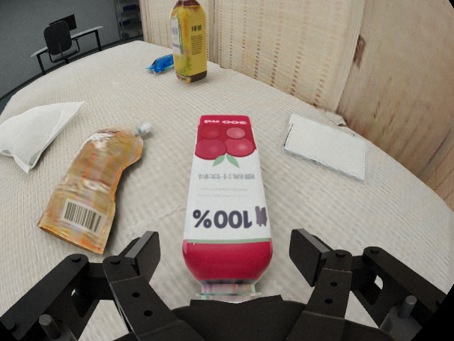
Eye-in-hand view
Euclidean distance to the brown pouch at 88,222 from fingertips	12.9 centimetres.
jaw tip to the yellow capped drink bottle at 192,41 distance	33.6 centimetres.
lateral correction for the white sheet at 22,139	Left: 33.6 centimetres.
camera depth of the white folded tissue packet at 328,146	23.5 centimetres.
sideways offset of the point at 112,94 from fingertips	Left: 23.4 centimetres.
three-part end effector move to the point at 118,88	Left: 22.9 centimetres, up: 20.5 centimetres, forward: 27.0 centimetres.
